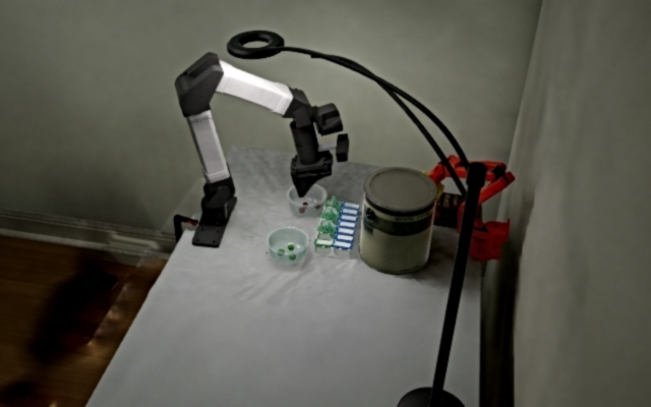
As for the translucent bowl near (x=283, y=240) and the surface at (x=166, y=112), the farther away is the surface at (x=166, y=112).
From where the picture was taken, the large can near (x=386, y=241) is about 5.6 feet away.
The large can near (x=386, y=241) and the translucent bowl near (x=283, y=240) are 0.9 feet apart.
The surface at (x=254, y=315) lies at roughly 5.4 feet from the camera.
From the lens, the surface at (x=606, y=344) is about 3.0 feet away.
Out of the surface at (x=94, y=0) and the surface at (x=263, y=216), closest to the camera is the surface at (x=263, y=216).
